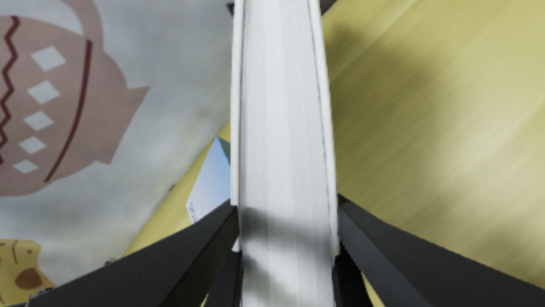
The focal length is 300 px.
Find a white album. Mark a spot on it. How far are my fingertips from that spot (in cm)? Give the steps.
Where the fingertips would meet: at (287, 209), depth ~ 10.1 cm
White album: at (271, 0), depth ~ 6.6 cm
Ahead = object depth - fingertip depth = 6.6 - 10.1 = -3.5 cm
Right of the fingertips ~ -0.4 cm
Down from the fingertips ~ -5.6 cm
Distance = sqrt(ahead**2 + right**2 + down**2) = sqrt((-3.5)**2 + (-0.4)**2 + (-5.6)**2) = 6.6 cm
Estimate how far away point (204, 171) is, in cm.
31.8
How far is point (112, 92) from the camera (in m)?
0.24
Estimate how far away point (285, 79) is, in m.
0.07
